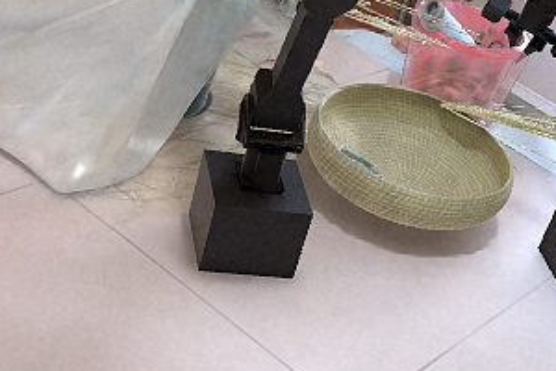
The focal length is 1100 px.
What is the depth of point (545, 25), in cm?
203.1
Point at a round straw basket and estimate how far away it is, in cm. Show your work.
Position in the image: (445, 191)
Edge pixels: (309, 124), (511, 191)
Size in the image = √((511 - 309)² + (191 - 124)²) = 213 px
True size ≈ 34.2 cm
Distance from the camera = focal length · true size / size in the image = 1100 · 34.2 / 213 = 176.6 cm
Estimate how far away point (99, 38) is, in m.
1.663
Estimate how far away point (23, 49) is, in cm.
167.9
